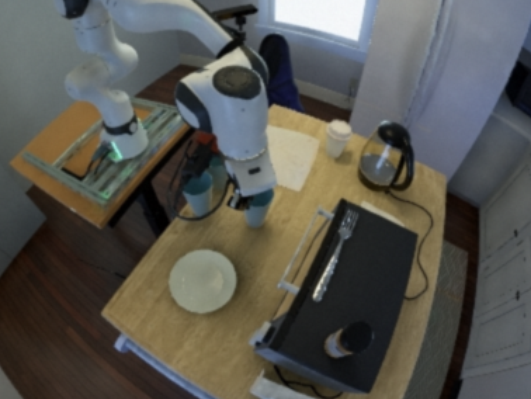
| width of the white plate at pixel column 211, row 281 in scene | 17.2 centimetres |
| farther one between the white plate at pixel column 211, row 281 and the black toaster oven at pixel column 368, row 281 | the white plate |
| the glass electric kettle at pixel column 385, row 169 depth (from camera) | 74.0 centimetres |
